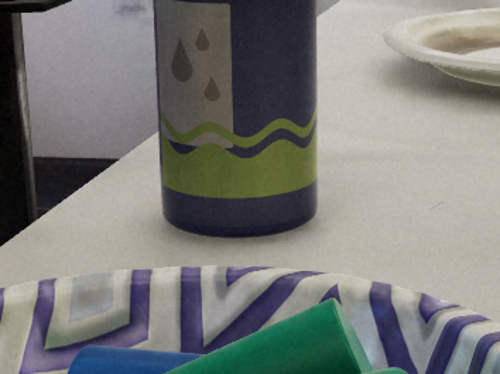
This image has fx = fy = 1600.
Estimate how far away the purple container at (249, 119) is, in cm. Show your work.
Real span ≈ 5.0 cm
Endpoints: (158, 119), (317, 119)
Span in the image = 317 - 158 = 159 px
Depth = focal length * real span / span in the image = 1600 * 5.0 / 159 = 50.3 cm
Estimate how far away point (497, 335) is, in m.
0.315
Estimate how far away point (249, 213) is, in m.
0.497
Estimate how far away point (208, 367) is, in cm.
29.1
